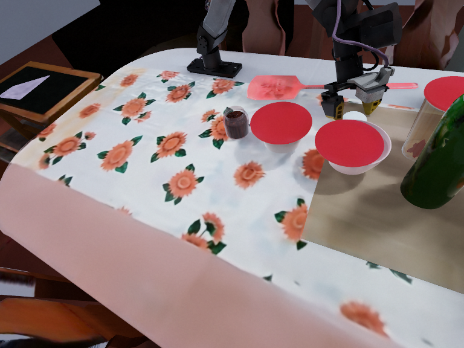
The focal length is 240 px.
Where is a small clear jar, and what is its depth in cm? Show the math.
Position in the image: (238, 127)
Opposite edges: (232, 105), (239, 139)
Size in the image = √((239 − 232)² + (139 − 105)²) = 35 px
Actual size ≈ 8.7 cm
Depth = focal length × actual size ÷ size in the image = 240 × 8.7 ÷ 35 = 59.7 cm
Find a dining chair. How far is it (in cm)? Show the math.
Position in the image: (260, 25)
Opposite edges: (245, 28), (282, 28)
Size in the image = 282 − 245 = 37 px
Actual size ≈ 13.1 cm
Depth = focal length × actual size ÷ size in the image = 240 × 13.1 ÷ 37 = 85.0 cm
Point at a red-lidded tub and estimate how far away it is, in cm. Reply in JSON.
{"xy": [347, 147], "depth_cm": 47.2}
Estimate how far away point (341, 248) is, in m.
0.439
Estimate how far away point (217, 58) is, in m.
0.814
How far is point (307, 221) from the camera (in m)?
0.479
